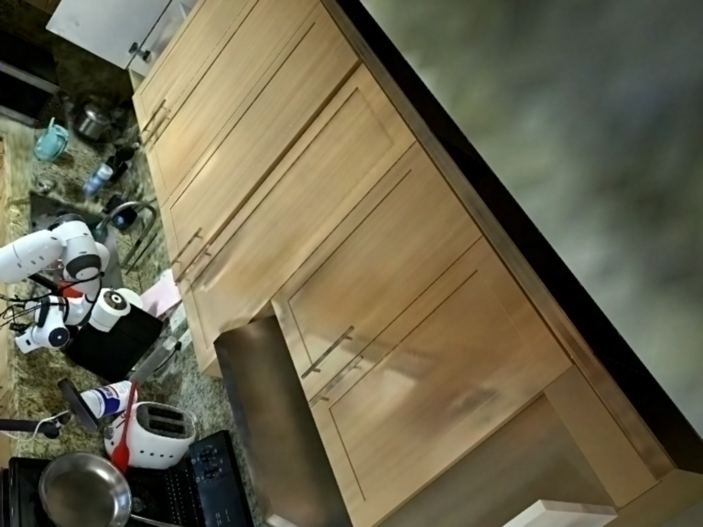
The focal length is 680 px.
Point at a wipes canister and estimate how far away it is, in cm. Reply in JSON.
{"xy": [113, 398], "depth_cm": 253.5}
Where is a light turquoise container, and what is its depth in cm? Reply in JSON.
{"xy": [50, 137], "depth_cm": 339.5}
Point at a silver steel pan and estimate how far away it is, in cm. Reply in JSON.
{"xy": [91, 477], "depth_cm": 228.0}
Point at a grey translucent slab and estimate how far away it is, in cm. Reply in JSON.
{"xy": [145, 370], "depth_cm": 272.6}
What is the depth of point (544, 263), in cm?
177.0
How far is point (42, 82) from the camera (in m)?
3.433
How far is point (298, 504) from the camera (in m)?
1.622
